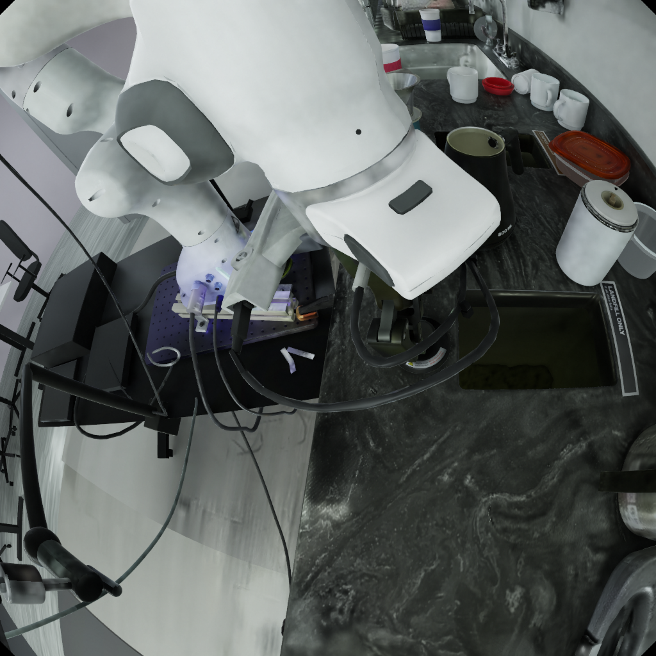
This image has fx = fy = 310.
estimated depth of the surface at <523, 120> (millimeters): 549
measured distance the small red bowl seen at <496, 82> to the white mug seen at <462, 84> (millimeters): 206
estimated depth of the white canister seen at <582, 241> (millimeters): 309
closest between the small red bowl seen at <496, 82> and the surface at <211, 632>: small red bowl seen at <496, 82>
front-most of the surface at <271, 297>, the white mug seen at <462, 84>: surface at <271, 297>
farther from camera (the surface at <545, 266> vs the surface at <218, 483>): surface at <218, 483>
farthest of the surface at <277, 551> and the surface at <436, 643>: surface at <277, 551>
